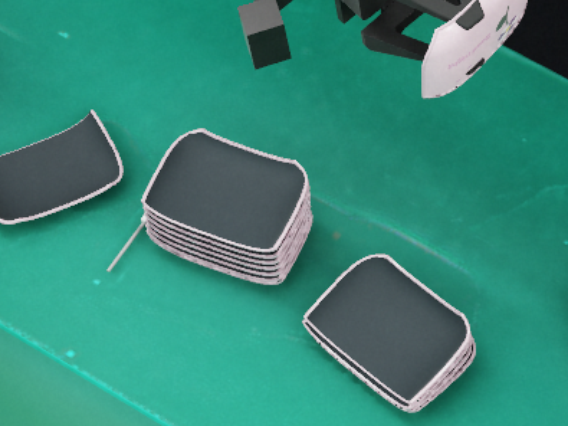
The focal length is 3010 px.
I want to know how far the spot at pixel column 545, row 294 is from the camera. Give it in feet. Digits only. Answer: 6.8
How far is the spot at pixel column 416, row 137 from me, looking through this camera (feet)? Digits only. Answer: 7.0
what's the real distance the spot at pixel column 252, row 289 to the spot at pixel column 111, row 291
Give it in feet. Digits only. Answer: 0.3
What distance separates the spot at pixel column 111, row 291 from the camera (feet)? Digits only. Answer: 6.8
